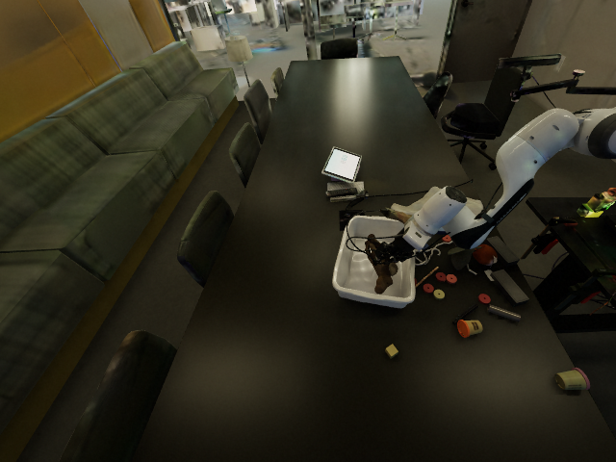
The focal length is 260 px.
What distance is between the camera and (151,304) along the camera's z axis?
194.0cm

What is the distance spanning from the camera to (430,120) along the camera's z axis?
5.698ft

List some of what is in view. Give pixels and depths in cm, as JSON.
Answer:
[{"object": "chair", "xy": [474, 126], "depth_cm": 212.6}, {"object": "tablet", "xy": [337, 167], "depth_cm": 137.1}]

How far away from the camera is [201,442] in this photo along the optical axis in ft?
2.355

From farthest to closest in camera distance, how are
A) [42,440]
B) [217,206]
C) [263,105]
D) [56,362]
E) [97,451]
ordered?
[263,105] → [56,362] → [42,440] → [217,206] → [97,451]

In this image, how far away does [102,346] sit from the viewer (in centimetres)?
177.7

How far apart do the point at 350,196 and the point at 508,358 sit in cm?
87.6

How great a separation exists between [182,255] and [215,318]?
0.269 meters

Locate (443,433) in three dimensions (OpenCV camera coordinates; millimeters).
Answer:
(349, 518, 629)

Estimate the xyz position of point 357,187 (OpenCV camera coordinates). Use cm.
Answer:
(27.1, -23.3, 134.7)

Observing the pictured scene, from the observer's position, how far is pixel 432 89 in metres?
1.903

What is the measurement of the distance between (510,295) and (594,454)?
15.88 inches

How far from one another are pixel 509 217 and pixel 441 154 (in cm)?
106.7

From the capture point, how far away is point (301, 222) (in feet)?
4.034

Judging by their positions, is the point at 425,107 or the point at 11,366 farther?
the point at 425,107

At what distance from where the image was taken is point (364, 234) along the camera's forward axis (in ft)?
3.587

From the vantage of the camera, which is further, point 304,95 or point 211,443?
point 304,95

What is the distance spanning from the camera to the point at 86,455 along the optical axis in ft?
2.115
